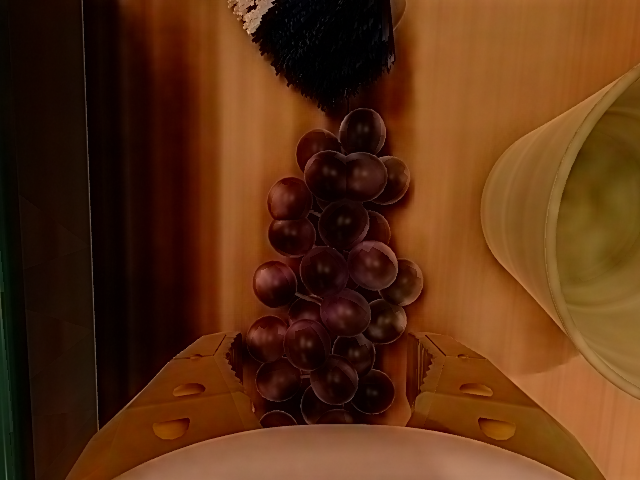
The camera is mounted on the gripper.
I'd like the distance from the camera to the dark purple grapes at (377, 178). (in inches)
5.7
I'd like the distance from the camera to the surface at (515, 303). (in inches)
7.0
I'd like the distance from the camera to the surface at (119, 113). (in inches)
6.6
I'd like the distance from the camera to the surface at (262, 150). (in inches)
6.7
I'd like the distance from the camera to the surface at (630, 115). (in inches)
5.7
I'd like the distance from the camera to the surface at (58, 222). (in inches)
5.5
